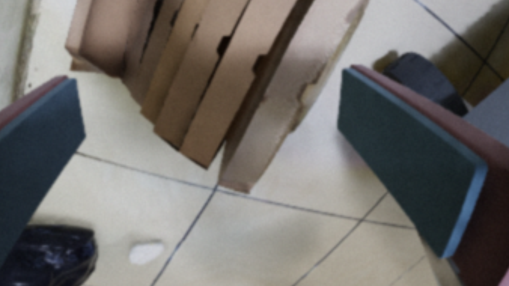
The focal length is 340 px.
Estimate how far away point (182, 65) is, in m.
0.235
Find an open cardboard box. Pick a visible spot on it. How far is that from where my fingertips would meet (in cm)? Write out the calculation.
Where the fingertips would meet: pixel (209, 89), depth ≈ 11.0 cm
Open cardboard box: pixel (220, 115), depth ≈ 22.8 cm
Forward = object depth − fingertip depth = 22.8 − 11.0 = 11.8 cm
Right of the fingertips ≈ 0.7 cm
Down from the fingertips ≈ 0.8 cm
Distance = √(forward² + right² + down²) = √(11.8² + 0.7² + 0.8²) = 11.8 cm
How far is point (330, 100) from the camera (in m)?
0.469
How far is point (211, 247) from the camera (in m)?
0.634
